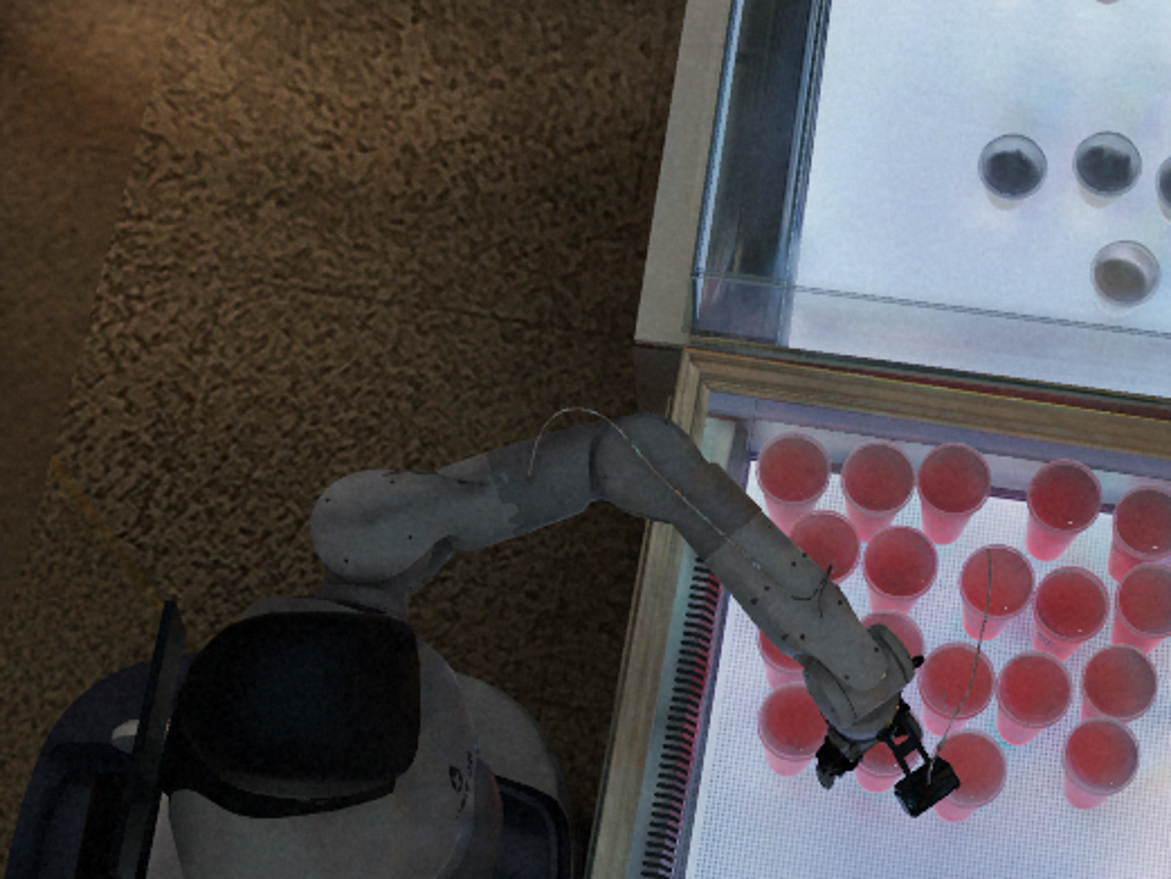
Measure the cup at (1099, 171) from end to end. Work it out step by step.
Real size: about 9.7 cm
Edge pixels: (1078, 193), (1130, 142)
Apparent size = sqrt((1130 - 1078)^2 + (193 - 142)^2) = 73 px
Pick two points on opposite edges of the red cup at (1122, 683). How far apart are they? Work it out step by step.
Real size: about 8.9 cm
Edge pixels: (1081, 680), (1157, 687)
Apparent size = sqrt((1157 - 1081)^2 + (687 - 680)^2) = 76 px
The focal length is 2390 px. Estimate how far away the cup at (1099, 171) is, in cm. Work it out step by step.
Distance = focal length * real size / apparent size = 2390 * 9.7 / 73 = 317.6 cm
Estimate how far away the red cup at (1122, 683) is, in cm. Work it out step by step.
Distance = focal length * real size / apparent size = 2390 * 8.9 / 76 = 279.9 cm
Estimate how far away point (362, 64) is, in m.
3.873
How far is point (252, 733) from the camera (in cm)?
200.3
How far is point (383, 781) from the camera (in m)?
2.078
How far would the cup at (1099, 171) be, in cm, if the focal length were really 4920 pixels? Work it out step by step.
Distance = focal length * real size / apparent size = 4920 * 9.7 / 73 = 653.8 cm
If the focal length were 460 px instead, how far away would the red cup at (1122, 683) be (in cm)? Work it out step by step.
Distance = focal length * real size / apparent size = 460 * 8.9 / 76 = 53.9 cm
